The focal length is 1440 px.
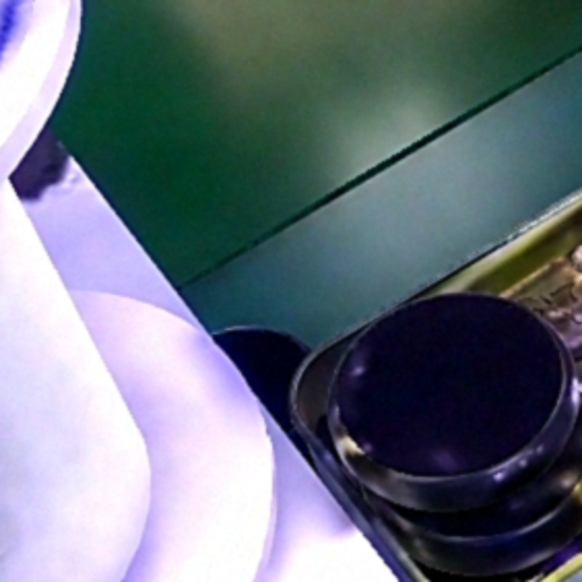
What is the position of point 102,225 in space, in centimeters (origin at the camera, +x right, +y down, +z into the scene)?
(-2.3, -0.8, 17.5)

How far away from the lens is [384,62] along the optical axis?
30.5cm

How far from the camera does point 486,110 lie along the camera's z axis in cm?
28.6

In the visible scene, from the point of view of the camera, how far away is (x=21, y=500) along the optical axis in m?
0.120

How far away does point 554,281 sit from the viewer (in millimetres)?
242

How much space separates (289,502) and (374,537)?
3.03 inches

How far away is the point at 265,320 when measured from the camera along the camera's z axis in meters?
0.262

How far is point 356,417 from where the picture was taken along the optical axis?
209mm

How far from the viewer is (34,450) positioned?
119mm

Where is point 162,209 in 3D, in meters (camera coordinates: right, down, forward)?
(-0.026, -0.016, 0.291)

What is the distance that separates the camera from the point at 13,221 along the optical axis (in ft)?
0.382
